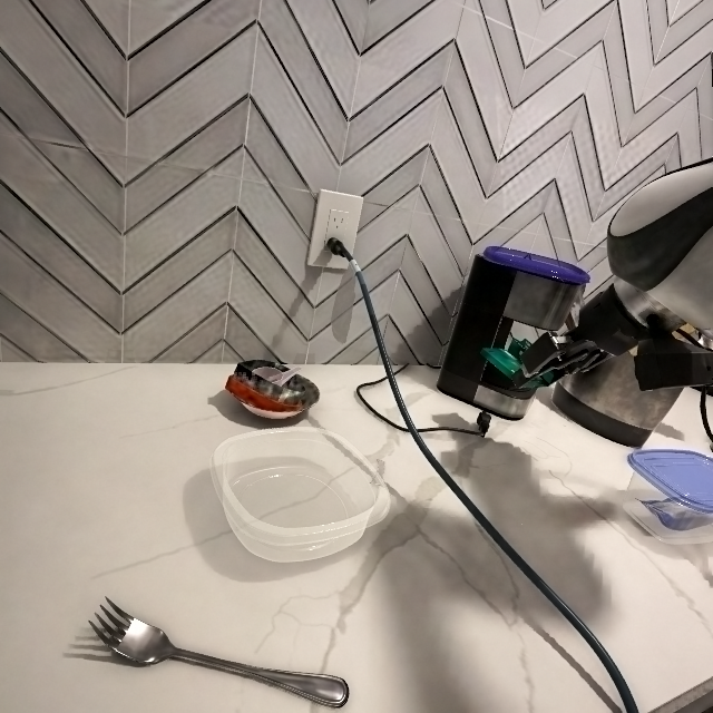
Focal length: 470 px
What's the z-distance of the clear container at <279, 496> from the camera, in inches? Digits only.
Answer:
20.1
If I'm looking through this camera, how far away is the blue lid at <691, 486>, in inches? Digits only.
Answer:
22.8
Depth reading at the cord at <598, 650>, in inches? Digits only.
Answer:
15.1
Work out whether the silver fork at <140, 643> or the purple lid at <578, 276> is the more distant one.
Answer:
purple lid
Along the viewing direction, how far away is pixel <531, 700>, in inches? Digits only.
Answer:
14.2
